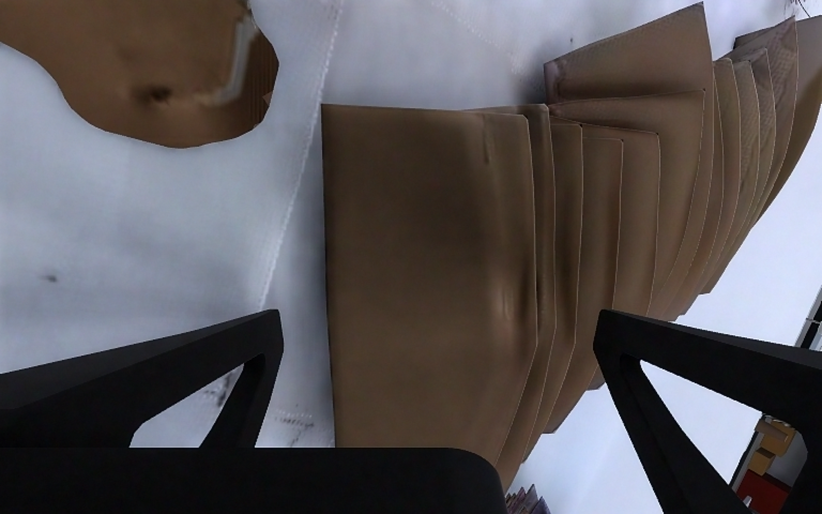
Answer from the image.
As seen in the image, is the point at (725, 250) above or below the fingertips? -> above
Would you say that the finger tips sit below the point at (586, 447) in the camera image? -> no
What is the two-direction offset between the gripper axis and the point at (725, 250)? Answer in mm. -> right: 180 millimetres; down: 20 millimetres
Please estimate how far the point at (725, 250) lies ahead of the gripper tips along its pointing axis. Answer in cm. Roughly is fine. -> 12 centimetres
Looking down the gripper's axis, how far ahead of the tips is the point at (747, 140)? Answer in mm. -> 111 millimetres
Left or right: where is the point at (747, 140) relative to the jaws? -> right
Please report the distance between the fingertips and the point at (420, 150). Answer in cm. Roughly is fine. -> 5 centimetres
